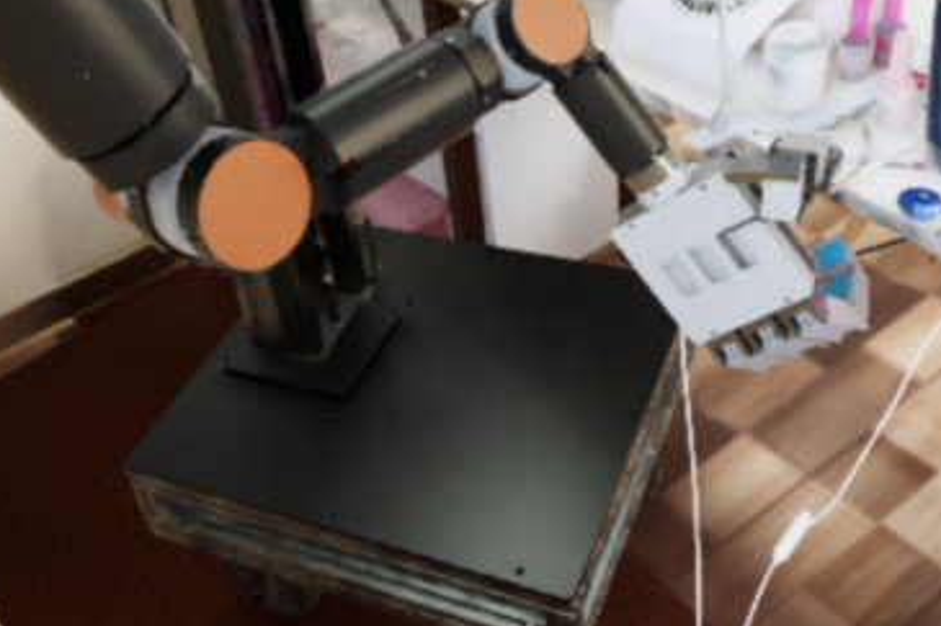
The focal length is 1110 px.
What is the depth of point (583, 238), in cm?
208.1
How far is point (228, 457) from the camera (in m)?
1.318
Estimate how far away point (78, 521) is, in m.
1.766
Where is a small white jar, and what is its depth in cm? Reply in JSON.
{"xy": [800, 81], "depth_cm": 98.2}
